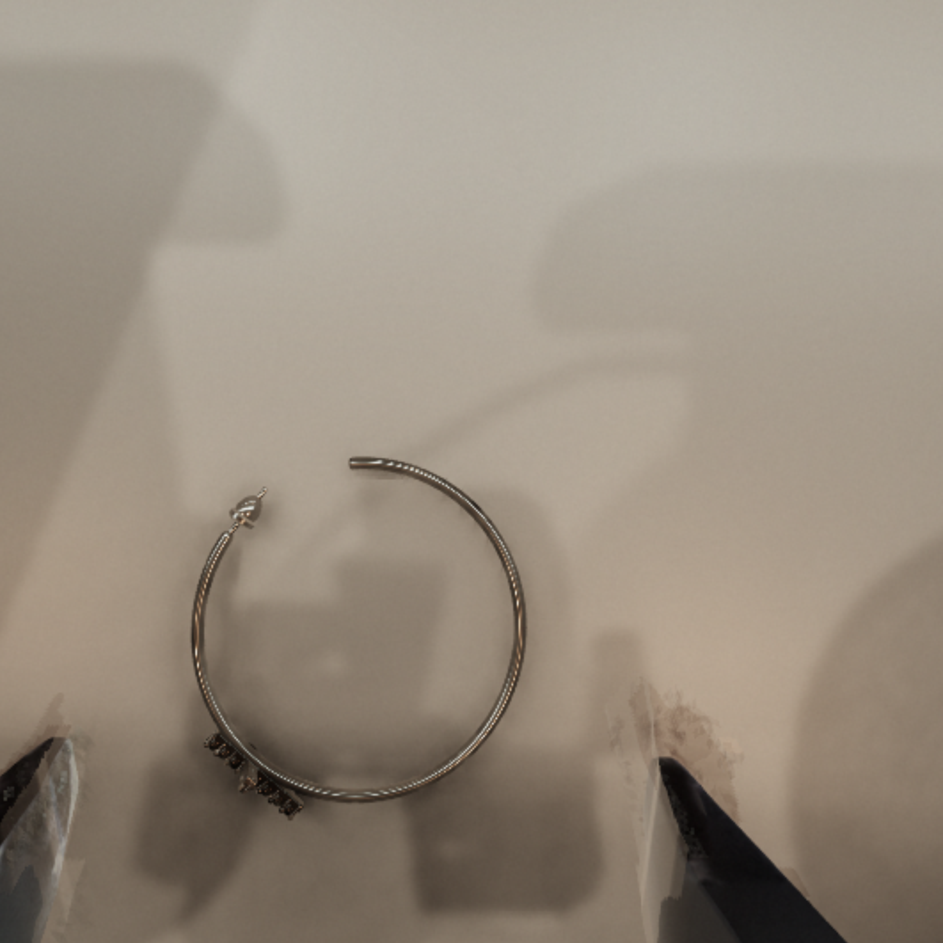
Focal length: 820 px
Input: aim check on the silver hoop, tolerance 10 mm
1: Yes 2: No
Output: 2: No
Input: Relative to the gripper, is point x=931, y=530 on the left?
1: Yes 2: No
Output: 2: No
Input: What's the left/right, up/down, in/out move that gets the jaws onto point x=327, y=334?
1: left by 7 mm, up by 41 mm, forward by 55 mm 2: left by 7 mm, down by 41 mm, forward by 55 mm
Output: 1: left by 7 mm, up by 41 mm, forward by 55 mm
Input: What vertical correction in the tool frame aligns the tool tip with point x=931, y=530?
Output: up by 11 mm
